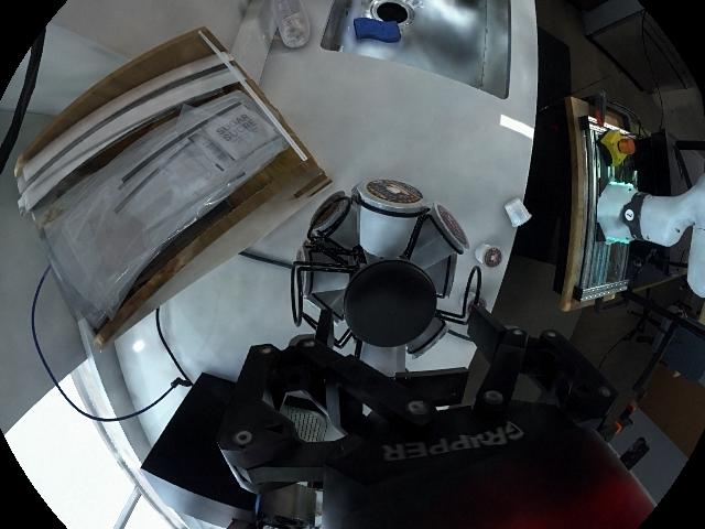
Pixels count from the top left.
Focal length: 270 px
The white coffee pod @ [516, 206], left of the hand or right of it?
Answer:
right
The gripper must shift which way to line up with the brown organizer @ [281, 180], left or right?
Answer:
left
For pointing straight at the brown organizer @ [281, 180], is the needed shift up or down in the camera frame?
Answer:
up
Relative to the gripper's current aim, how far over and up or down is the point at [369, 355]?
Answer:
left by 0.7 in / down by 2.0 in
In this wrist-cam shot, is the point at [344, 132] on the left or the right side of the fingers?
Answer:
left
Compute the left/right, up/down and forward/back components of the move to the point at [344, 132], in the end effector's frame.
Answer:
left by 1.8 in / up by 7.6 in / forward by 13.7 in
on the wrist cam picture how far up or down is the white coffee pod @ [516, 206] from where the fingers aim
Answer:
up by 2.7 in
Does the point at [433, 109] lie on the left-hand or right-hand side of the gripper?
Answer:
right
